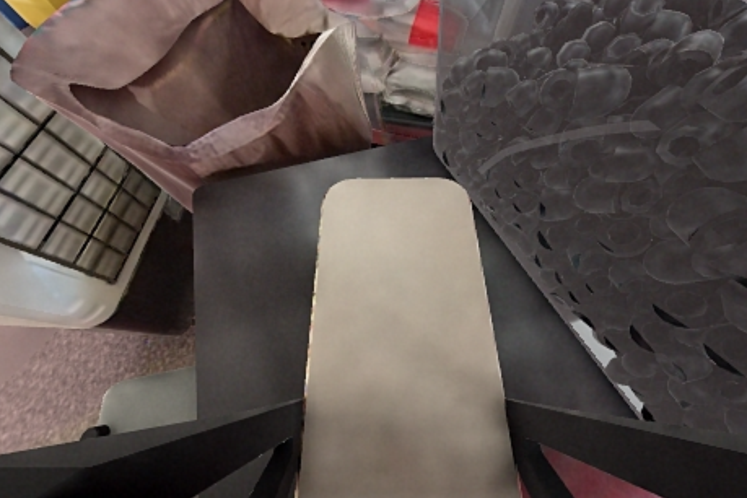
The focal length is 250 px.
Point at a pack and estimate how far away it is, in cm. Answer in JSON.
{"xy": [404, 70], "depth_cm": 56.2}
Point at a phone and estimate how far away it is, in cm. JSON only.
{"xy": [396, 272], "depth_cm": 10.9}
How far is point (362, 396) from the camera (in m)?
0.091
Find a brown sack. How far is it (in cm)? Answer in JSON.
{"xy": [228, 18], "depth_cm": 41.5}
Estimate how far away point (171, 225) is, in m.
0.704
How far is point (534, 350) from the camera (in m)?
0.158
